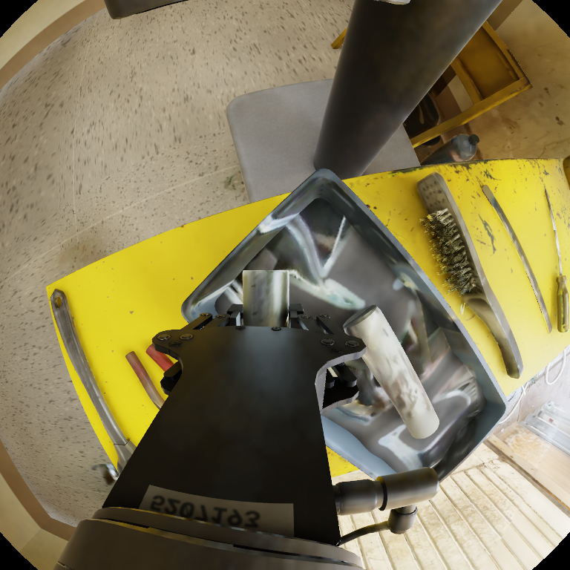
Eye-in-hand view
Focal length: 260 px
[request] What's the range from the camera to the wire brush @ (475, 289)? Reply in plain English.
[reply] That's 9.8 inches.
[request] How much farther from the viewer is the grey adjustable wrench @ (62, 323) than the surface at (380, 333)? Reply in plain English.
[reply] by 3.5 inches
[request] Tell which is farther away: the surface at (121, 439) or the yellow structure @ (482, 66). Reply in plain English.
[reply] The yellow structure @ (482, 66).
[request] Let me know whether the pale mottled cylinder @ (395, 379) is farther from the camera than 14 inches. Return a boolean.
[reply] False
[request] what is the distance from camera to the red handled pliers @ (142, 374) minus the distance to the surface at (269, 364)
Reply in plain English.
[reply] The red handled pliers @ (142, 374) are farther by 7.4 inches.
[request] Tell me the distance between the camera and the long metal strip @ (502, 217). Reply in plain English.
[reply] Depth: 11.0 inches.
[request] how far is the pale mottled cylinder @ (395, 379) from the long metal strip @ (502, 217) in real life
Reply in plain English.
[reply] I get 12.1 inches.
